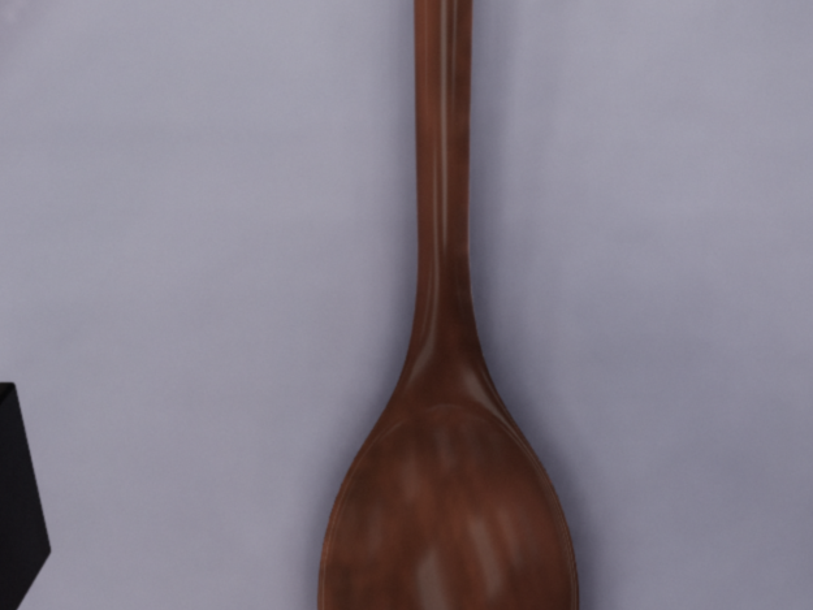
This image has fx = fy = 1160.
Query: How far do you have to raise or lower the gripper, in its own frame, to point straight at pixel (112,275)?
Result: down: 0.5 inches
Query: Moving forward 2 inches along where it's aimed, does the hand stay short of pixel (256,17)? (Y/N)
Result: Y
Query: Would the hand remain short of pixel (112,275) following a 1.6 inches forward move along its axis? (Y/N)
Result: Y
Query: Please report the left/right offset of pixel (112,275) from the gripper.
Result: left: 2.4 inches
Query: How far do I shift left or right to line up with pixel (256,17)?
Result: left: 1.4 inches
